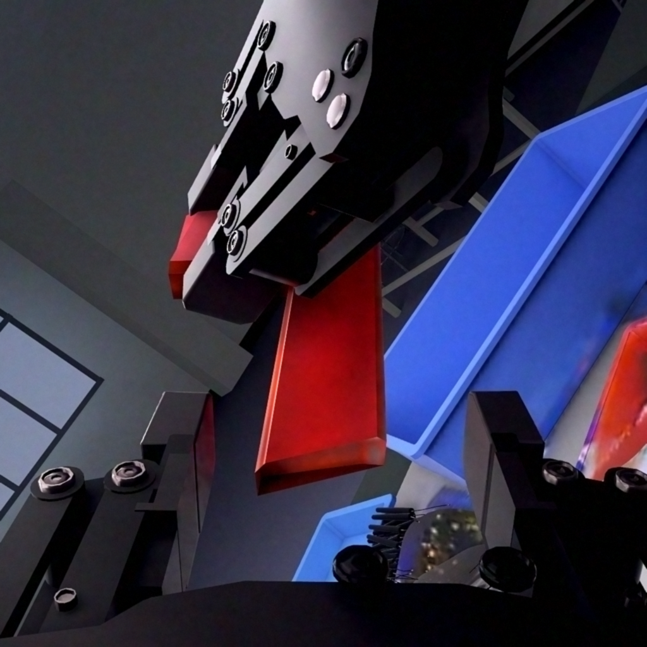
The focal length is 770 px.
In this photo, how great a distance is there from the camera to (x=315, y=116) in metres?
0.123

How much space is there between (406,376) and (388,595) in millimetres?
1162

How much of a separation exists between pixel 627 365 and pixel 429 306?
466 mm

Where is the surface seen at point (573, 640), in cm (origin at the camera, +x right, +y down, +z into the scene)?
(2.5, 3.2, 7.9)

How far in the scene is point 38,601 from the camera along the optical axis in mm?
109

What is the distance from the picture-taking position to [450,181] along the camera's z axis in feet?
0.410

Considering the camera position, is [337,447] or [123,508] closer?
[123,508]

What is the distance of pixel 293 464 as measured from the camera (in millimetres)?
152

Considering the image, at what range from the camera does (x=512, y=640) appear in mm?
79

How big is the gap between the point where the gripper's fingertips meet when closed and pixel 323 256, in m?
0.034

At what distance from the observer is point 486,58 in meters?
0.125

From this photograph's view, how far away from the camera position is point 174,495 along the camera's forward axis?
0.106 metres

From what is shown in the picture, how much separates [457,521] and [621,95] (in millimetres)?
1109

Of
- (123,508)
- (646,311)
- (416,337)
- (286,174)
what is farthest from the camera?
(416,337)

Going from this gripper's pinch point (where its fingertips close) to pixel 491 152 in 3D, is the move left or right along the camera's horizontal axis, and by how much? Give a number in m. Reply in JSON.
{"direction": "right", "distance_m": 0.023}

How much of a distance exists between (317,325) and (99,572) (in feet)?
0.271

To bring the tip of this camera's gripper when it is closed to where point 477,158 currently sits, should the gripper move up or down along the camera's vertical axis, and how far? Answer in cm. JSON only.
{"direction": "up", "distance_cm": 4.5}

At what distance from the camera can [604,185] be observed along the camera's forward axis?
998 millimetres

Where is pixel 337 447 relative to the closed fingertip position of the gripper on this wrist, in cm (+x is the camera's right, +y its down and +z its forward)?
(0.0, 0.5, 1.0)

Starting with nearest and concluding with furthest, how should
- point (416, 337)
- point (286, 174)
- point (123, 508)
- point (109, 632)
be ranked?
point (109, 632)
point (123, 508)
point (286, 174)
point (416, 337)

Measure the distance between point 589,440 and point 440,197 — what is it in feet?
2.321

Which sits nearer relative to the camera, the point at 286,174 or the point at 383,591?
the point at 383,591

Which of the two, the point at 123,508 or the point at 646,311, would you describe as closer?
the point at 123,508

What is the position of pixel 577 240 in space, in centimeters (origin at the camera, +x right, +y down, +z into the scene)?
(32.4, -10.6, 98.8)

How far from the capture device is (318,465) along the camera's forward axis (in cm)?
15.3

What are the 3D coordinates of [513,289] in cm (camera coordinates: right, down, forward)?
(31.5, -5.7, 128.3)

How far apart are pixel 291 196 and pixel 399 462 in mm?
1222
